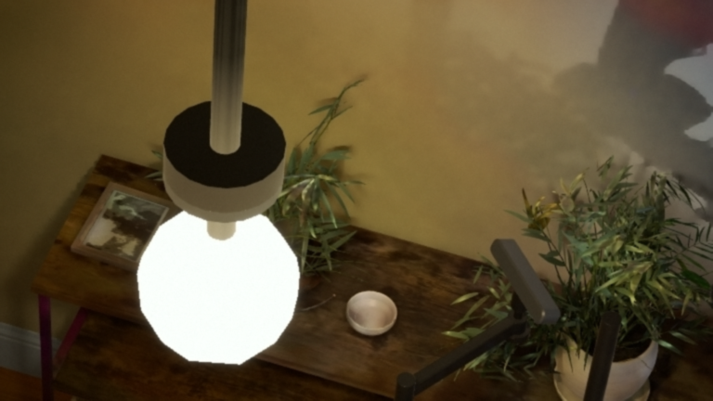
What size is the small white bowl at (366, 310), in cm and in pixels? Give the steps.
Physical span ≈ 9.2 cm
Edge pixels: (346, 313), (397, 313)
Span in pixels = 397 − 346 = 51 px
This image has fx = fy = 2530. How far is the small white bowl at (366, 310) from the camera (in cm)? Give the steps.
Distance from the camera = focal length × physical span ÷ span in pixels = 2530 × 9.2 ÷ 51 = 456.4 cm
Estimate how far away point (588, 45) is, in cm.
425.5
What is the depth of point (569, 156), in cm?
445.1
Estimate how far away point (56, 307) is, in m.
5.212
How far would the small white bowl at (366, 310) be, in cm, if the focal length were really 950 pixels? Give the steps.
Distance from the camera = focal length × physical span ÷ span in pixels = 950 × 9.2 ÷ 51 = 171.4 cm
